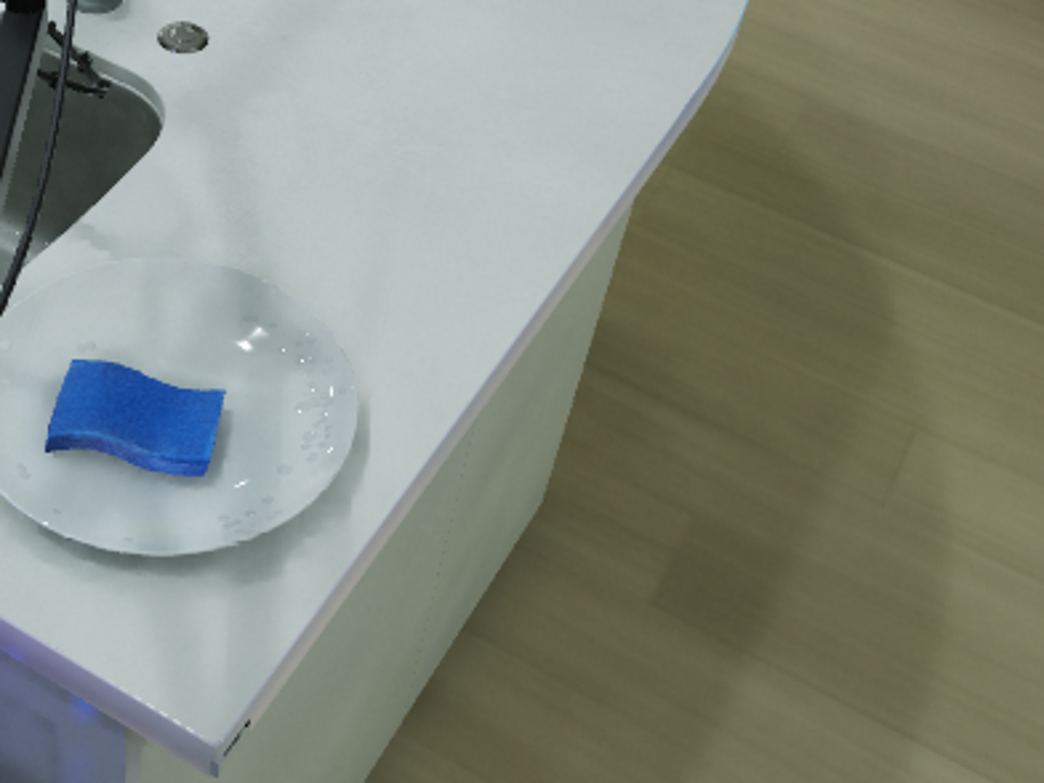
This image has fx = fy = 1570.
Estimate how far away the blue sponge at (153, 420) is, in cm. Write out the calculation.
Actual size ~ 11.0 cm
Edge pixels: (56, 402), (215, 432)
Size in the image = sqrt((215 - 56)**2 + (432 - 402)**2) = 162 px
Distance = focal length * actual size / size in the image = 1570 * 11.0 / 162 = 106.6 cm
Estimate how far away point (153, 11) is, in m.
1.45
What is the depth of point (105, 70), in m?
1.40
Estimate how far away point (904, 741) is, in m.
2.04
